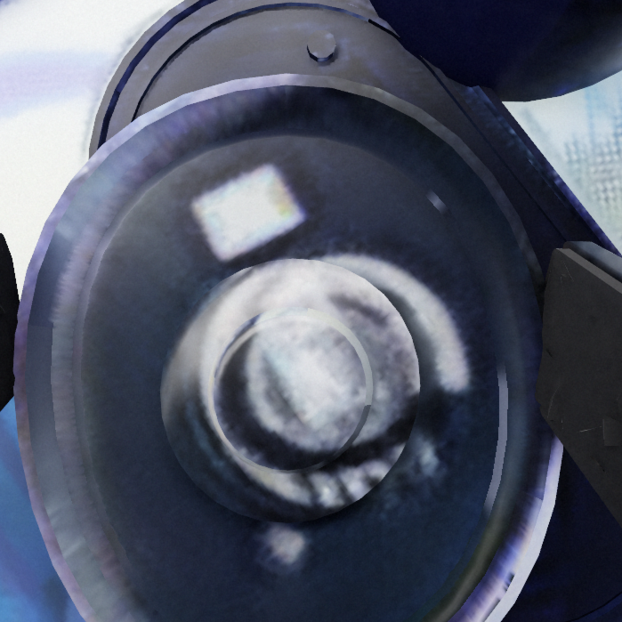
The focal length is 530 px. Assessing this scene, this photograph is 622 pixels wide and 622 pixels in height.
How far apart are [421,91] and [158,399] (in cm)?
9.7

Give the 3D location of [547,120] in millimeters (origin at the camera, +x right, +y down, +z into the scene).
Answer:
(60, -48, 135)

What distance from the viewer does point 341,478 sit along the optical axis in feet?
0.249

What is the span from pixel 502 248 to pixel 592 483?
3.5 centimetres

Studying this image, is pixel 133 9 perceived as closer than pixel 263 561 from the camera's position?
No

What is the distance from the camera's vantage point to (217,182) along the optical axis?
3.37 inches

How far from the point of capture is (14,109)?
129 millimetres

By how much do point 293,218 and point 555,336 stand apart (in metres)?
0.043

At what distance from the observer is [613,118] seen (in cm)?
13.6

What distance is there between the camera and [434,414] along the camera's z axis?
0.085m

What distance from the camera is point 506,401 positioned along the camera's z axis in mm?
84

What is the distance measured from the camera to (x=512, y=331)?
0.084 meters

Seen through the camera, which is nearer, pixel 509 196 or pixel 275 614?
pixel 275 614

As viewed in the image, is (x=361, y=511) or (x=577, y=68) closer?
(x=361, y=511)

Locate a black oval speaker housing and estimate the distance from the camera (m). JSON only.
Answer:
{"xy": [344, 440], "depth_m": 0.072}

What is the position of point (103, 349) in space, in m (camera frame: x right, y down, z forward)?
(-0.033, 0.006, 0.084)

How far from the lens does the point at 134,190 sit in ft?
0.278

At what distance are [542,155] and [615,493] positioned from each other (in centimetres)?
9.2
